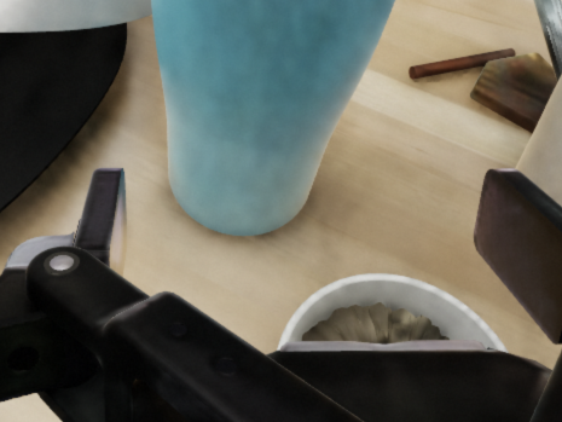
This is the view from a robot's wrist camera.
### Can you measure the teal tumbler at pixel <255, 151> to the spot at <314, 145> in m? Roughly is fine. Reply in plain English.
The distance from the teal tumbler at pixel <255, 151> to the spot at <314, 145> is 0.03 m.

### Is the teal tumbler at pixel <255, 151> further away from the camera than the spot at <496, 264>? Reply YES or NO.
YES

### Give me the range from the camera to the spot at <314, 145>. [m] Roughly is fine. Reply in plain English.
The range from the camera to the spot at <314, 145> is 0.26 m.

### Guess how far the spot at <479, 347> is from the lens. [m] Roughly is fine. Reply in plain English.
Looking through the camera, the spot at <479, 347> is about 0.11 m away.

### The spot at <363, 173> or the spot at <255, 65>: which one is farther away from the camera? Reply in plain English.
As for the spot at <363, 173> and the spot at <255, 65>, the farther away is the spot at <363, 173>.

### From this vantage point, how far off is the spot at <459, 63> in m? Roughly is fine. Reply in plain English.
The distance from the camera to the spot at <459, 63> is 0.38 m.

